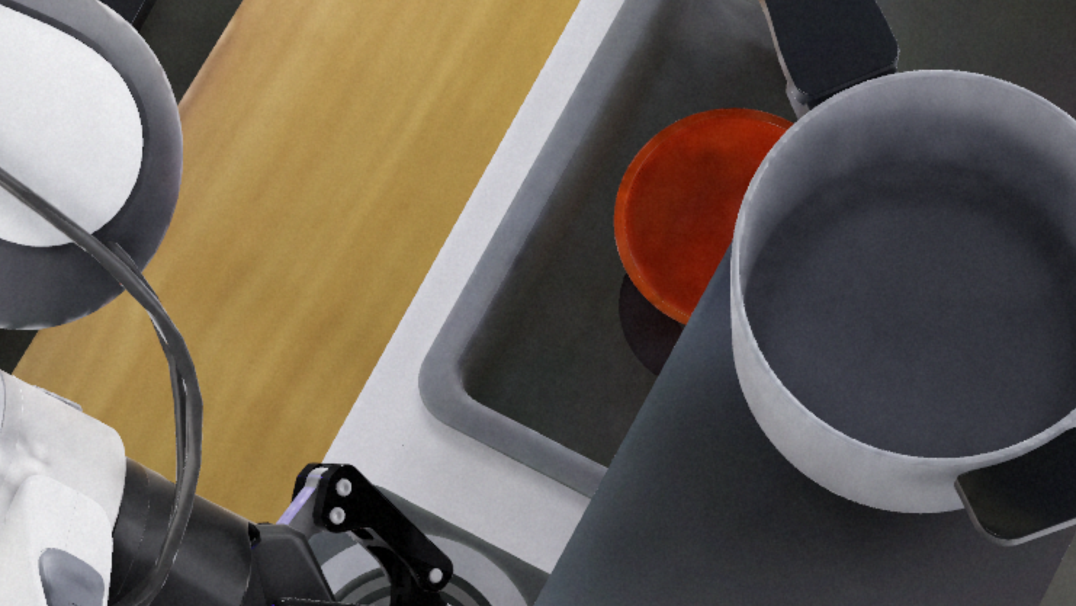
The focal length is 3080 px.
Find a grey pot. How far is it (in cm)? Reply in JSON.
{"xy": [1007, 276], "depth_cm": 99.7}
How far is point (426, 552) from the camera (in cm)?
107.3
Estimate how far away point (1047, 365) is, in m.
0.990
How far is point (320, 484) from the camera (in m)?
1.058
